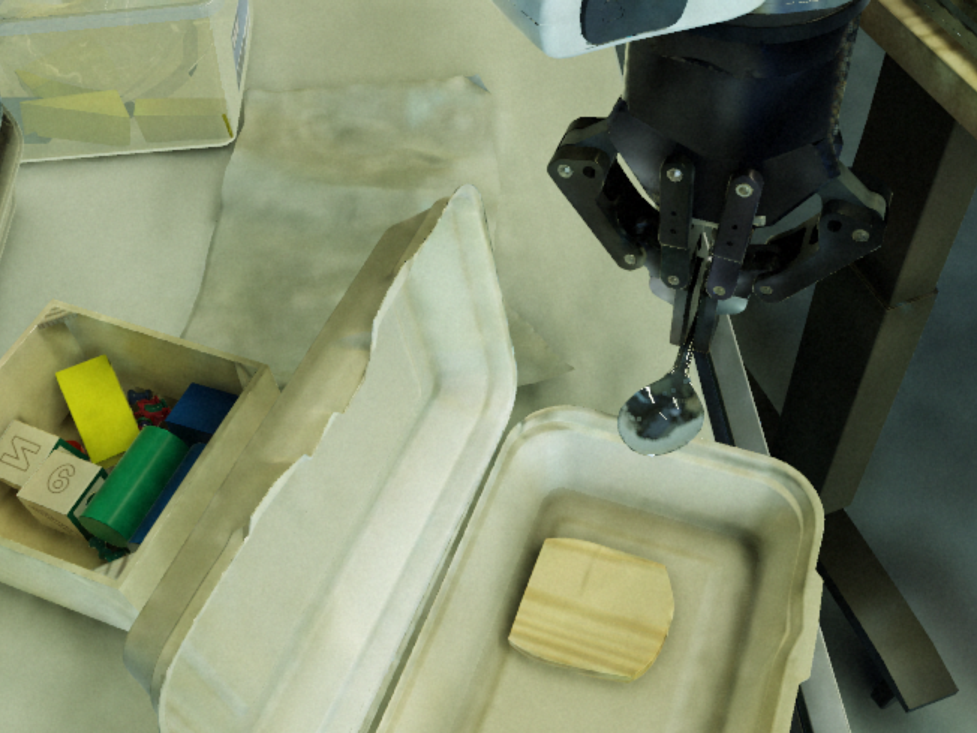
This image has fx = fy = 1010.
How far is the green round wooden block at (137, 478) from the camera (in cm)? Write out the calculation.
Physical span: about 6.1 cm
Endpoints: (98, 537), (169, 431)
Apparent span = sqrt((169 - 98)^2 + (537 - 431)^2) = 128 px
Distance = focal length * physical span / apparent span = 1010 * 6.1 / 128 = 48.1 cm
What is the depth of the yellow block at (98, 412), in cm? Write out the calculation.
Physical span: about 2.8 cm
Endpoints: (75, 422), (127, 401)
Apparent span = sqrt((127 - 75)^2 + (422 - 401)^2) = 56 px
Distance = focal length * physical span / apparent span = 1010 * 2.8 / 56 = 50.5 cm
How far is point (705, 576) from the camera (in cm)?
49.3
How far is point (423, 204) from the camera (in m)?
0.641
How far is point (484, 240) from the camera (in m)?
0.411
